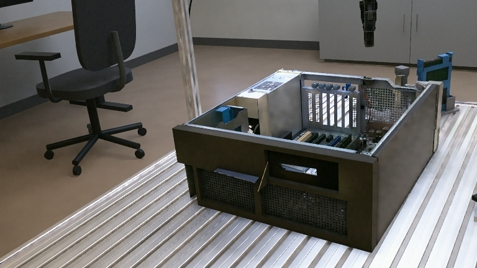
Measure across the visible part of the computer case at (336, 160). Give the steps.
Actual span ≈ 52.5 cm
Endpoints: (175, 148), (424, 168)
Span in the image = √((424 - 175)² + (168 - 148)²) = 250 px
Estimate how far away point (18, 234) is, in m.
2.254
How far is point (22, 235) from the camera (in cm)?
224.7
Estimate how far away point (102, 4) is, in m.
2.561
